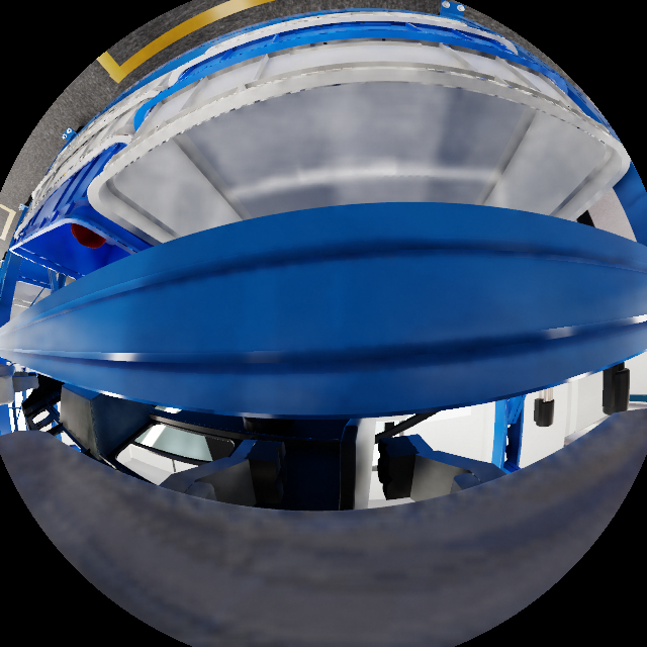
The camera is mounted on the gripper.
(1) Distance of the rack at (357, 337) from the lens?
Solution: 56 mm
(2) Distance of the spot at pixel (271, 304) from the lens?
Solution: 61 mm
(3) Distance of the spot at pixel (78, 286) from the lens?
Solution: 80 mm
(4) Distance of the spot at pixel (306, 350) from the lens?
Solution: 58 mm
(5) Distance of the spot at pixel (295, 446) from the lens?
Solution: 116 mm
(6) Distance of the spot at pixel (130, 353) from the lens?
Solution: 66 mm
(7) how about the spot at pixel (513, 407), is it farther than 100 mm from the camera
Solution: Yep
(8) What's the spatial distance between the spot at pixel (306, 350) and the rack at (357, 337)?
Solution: 13 mm
